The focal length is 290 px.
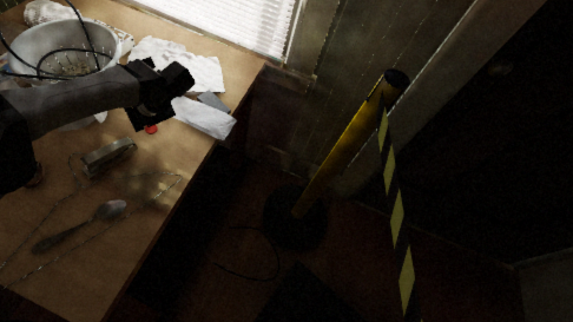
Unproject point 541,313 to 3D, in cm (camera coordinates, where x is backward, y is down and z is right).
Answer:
(-149.0, 67.4, 114.4)

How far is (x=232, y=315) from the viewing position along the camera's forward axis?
1.272m

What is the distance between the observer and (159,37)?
3.251 ft

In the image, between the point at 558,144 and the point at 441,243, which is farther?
the point at 441,243

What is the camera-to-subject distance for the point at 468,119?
3.426 feet

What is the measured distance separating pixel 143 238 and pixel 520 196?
139.7cm

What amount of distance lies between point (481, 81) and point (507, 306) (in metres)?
1.234

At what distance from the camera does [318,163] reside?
5.099 ft

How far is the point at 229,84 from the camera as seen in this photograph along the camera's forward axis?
94.5 cm

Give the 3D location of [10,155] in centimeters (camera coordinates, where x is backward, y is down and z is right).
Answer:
(-35.3, -0.9, -36.3)

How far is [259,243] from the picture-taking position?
4.732ft

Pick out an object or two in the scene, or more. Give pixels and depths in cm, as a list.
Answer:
- yellow post [298, 227]: 147.7 cm
- black cable [52, 78]: 62.2 cm
- spoon [107, 210]: 64.9 cm

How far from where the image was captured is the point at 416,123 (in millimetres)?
1099

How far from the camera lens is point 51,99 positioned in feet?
1.250

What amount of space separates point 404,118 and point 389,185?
0.585m

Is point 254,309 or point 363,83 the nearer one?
point 363,83

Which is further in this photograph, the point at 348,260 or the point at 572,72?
the point at 348,260

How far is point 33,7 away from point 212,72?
664mm
